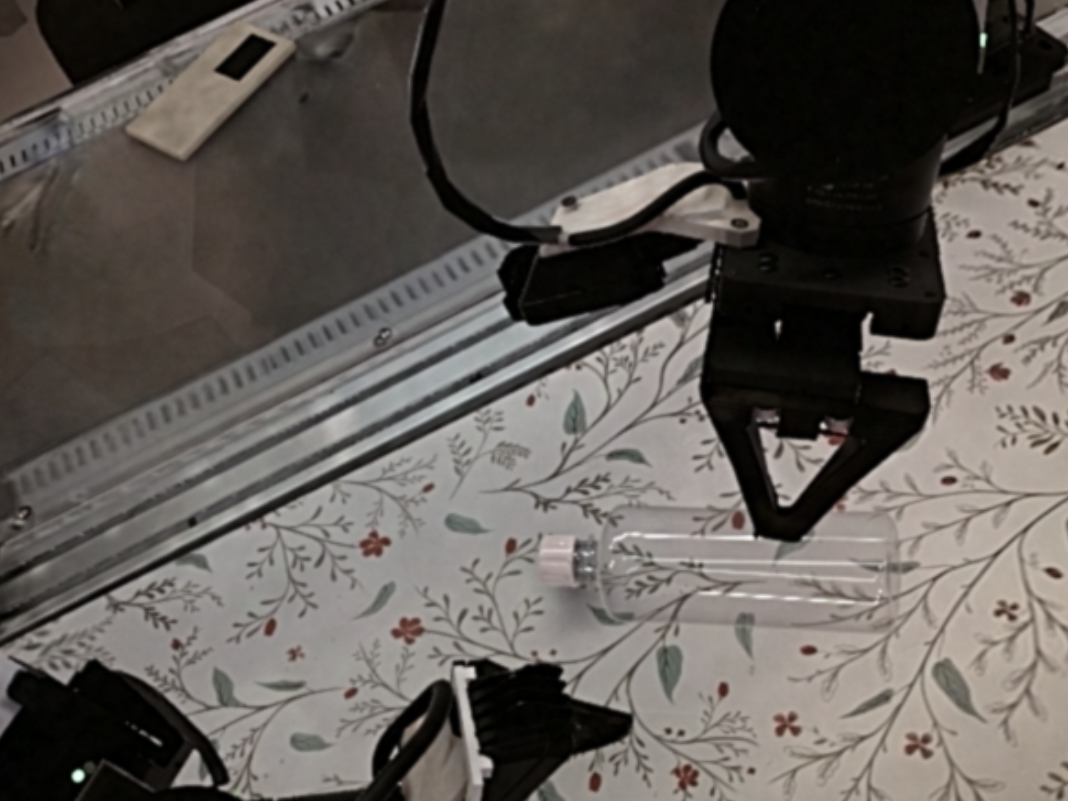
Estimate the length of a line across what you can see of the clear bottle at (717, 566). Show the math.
Real size ≈ 16.5 cm
Edge pixels: (571, 561), (901, 574)
Size in the image = √((901 - 571)² + (574 - 561)²) = 330 px
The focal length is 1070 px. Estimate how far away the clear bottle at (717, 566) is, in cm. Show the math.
Depth = focal length × real size / size in the image = 1070 × 16.5 / 330 = 53.5 cm
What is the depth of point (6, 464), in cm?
76.3
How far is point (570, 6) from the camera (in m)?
0.900
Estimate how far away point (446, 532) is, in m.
0.658
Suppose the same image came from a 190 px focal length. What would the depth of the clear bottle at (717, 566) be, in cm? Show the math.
Depth = focal length × real size / size in the image = 190 × 16.5 / 330 = 9.5 cm
